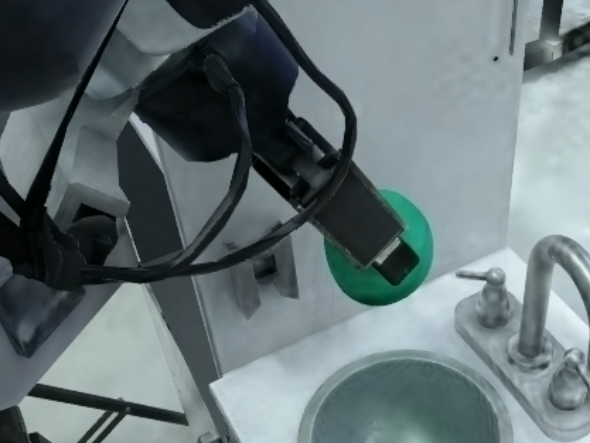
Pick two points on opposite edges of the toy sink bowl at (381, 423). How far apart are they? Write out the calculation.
Real size ≈ 16.5 cm
Edge pixels: (297, 440), (513, 440)
Size in the image = 513 - 297 = 216 px
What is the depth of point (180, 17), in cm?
33.7
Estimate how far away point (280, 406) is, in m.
0.688
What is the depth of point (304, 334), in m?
0.736
